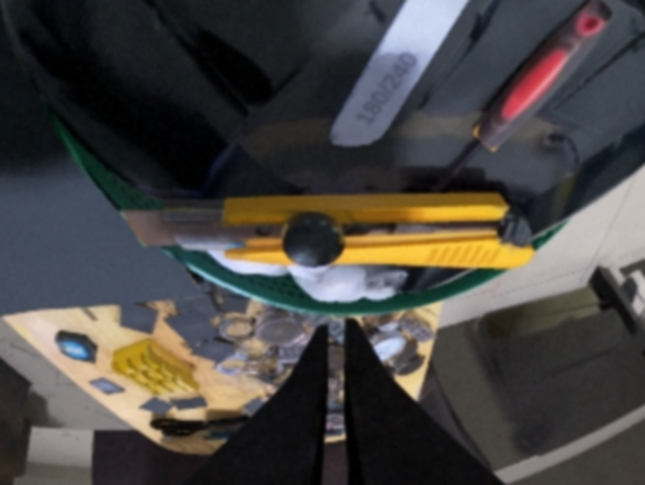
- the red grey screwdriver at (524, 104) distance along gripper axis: 7 centimetres
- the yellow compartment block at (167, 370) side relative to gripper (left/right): Left
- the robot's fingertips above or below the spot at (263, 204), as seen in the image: Below
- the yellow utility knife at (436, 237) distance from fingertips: 8 centimetres
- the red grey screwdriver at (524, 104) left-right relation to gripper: Right
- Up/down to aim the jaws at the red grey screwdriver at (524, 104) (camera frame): Up
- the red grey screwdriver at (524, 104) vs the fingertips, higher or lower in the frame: Higher
